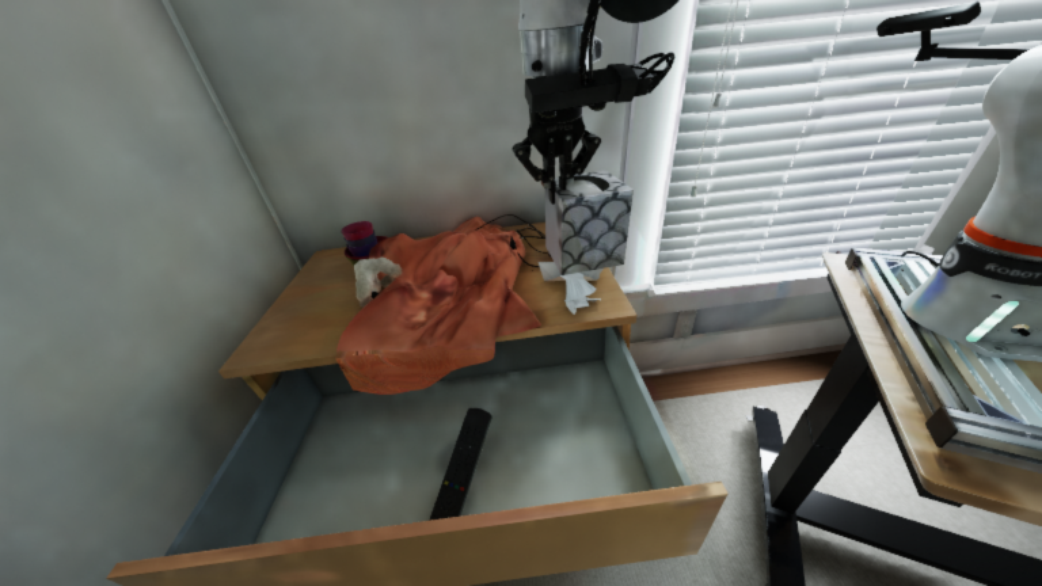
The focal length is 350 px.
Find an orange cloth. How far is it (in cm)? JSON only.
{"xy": [445, 333], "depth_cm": 65.9}
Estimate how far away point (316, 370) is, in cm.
83.4
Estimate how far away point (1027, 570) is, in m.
0.804
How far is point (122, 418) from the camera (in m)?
0.569
